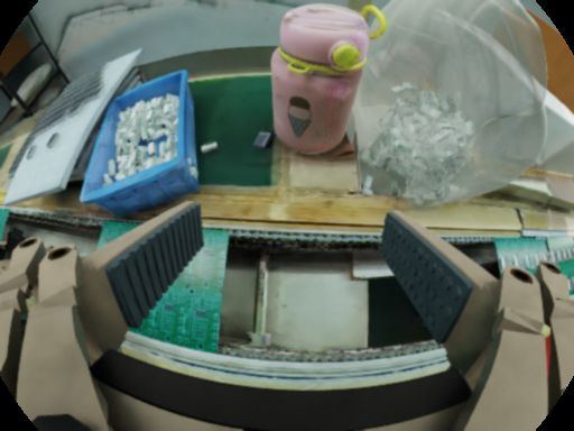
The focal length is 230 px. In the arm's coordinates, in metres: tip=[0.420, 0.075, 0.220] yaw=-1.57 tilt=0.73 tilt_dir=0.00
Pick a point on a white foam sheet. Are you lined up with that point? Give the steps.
White foam sheet: pixel (52, 168)
Where the gripper would land if it went straight down: (289, 281)
Gap right in the picture ≈ -0.306 m
Gap up in the picture ≈ 0.068 m
Picture right, in the arm's axes = (cos(yaw), sin(yaw)) = (cos(-1.57), sin(-1.57)) = (0.001, -1.000)
Picture up, in the arm's axes = (-sin(yaw), cos(yaw)) = (1.000, 0.001)
Move = gap right × picture right + gap up × picture up = -0.306 × (0.001, -1.000) + 0.068 × (1.000, 0.001) = (0.068, 0.306) m
New position = tip + move = (0.420, 0.075) + (0.068, 0.306) = (0.488, 0.381) m
Length of the move = √(0.068² + 0.306²) = 0.313 m
Lined up (within 0.02 m)? 0.313 ≥ 0.02, so no
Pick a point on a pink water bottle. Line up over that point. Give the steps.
Pink water bottle: pixel (301, 124)
Where the gripper would land if it went straight down: (289, 281)
Gap right in the picture ≈ 0.004 m
Gap up in the picture ≈ 0.127 m
Picture right, in the arm's axes = (cos(yaw), sin(yaw)) = (cos(-1.57), sin(-1.57)) = (0.001, -1.000)
Picture up, in the arm's axes = (-sin(yaw), cos(yaw)) = (1.000, 0.001)
Move = gap right × picture right + gap up × picture up = 0.004 × (0.001, -1.000) + 0.127 × (1.000, 0.001) = (0.127, -0.004) m
New position = tip + move = (0.420, 0.075) + (0.127, -0.004) = (0.547, 0.071) m
Length of the move = √(0.127² + (-0.004)²) = 0.127 m
Lined up already (within 0.02 m)? 0.127 ≥ 0.02, so no
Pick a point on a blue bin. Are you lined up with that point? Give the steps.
Blue bin: pixel (130, 201)
Where the gripper would land if it went straight down: (289, 281)
Gap right in the picture ≈ -0.179 m
Gap up in the picture ≈ 0.049 m
Picture right, in the arm's axes = (cos(yaw), sin(yaw)) = (cos(-1.57), sin(-1.57)) = (0.001, -1.000)
Picture up, in the arm's axes = (-sin(yaw), cos(yaw)) = (1.000, 0.001)
Move = gap right × picture right + gap up × picture up = -0.179 × (0.001, -1.000) + 0.049 × (1.000, 0.001) = (0.049, 0.179) m
New position = tip + move = (0.420, 0.075) + (0.049, 0.179) = (0.469, 0.254) m
Length of the move = √(0.049² + 0.179²) = 0.186 m
Lined up (within 0.02 m)? 0.186 ≥ 0.02, so no
